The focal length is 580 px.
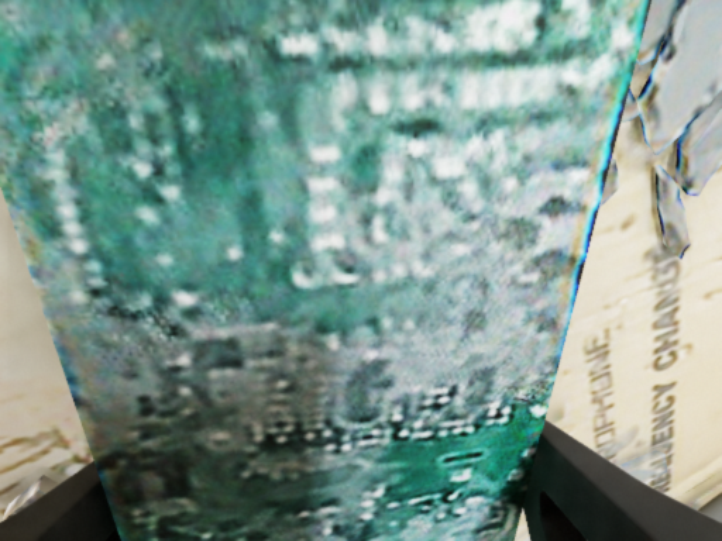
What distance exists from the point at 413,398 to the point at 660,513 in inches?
1.39

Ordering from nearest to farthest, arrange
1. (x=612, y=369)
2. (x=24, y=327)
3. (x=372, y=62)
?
(x=372, y=62) < (x=24, y=327) < (x=612, y=369)

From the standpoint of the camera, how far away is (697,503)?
24.1 centimetres

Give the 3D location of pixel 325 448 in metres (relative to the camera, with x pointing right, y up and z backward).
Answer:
(-0.006, -0.028, -0.090)

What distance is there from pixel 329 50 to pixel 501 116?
22 millimetres

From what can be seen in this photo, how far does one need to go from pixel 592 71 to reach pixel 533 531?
0.08 meters

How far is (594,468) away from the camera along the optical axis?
86 mm

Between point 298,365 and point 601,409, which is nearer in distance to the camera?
point 298,365

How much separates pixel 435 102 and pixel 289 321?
3.3cm

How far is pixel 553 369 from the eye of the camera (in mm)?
93

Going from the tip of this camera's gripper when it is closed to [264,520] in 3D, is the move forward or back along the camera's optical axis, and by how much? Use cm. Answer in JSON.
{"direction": "back", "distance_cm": 1.9}

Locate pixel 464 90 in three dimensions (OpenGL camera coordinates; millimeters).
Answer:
(12, 20, -65)

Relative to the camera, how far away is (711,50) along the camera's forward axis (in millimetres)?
118

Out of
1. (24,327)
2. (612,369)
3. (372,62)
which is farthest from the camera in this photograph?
(612,369)

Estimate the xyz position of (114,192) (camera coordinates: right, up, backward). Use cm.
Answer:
(-2.6, 0.8, -6.2)

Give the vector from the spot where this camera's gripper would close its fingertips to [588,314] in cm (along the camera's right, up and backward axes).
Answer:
(6.7, 2.2, -4.5)

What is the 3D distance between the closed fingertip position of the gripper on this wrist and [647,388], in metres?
0.12

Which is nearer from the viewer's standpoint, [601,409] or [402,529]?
[402,529]

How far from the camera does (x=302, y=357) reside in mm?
80

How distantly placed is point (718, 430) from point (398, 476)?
17.1 cm

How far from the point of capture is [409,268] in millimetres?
76

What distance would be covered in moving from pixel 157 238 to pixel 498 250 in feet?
0.14

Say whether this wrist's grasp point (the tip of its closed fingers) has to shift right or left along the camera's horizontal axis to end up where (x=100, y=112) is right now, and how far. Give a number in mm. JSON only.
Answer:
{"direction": "left", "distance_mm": 22}

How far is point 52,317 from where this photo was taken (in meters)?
0.07

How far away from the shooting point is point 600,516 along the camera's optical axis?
0.08m

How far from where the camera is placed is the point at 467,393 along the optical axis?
0.299 ft

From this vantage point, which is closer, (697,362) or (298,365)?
(298,365)
